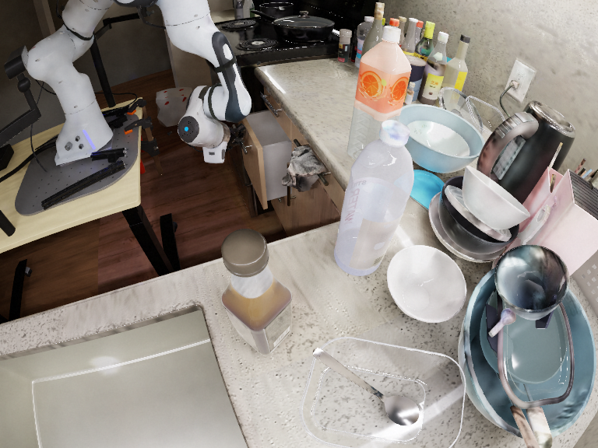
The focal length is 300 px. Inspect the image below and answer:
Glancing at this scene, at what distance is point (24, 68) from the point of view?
0.876 ft

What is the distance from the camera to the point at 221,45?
58.8 centimetres

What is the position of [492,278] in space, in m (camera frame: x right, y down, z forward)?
(0.272, 0.076, 0.350)

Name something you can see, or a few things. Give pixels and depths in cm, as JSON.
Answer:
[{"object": "white bowl", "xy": [441, 281], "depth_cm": 43.1}, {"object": "iced tea bottle", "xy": [257, 299], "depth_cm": 27.0}, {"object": "clear plastic bottle", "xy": [360, 218], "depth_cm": 36.3}, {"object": "power socket", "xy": [518, 75], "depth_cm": 61.8}]

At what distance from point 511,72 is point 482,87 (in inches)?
5.18

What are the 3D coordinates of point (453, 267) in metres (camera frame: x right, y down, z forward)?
(0.241, 0.067, 0.414)

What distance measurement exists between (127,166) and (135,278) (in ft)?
2.899

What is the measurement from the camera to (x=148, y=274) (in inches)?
55.14

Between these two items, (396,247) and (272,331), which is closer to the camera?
(272,331)

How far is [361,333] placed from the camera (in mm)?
405

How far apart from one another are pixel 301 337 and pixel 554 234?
15.73 inches

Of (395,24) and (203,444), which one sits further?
(395,24)

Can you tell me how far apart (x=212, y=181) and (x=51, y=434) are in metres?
1.661

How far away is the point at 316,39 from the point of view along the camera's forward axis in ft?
3.525

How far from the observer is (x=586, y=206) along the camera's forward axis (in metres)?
0.264

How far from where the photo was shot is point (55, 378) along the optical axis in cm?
43.4

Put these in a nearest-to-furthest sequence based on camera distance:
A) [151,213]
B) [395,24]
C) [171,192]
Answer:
[395,24] < [151,213] < [171,192]

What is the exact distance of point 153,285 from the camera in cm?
44.3
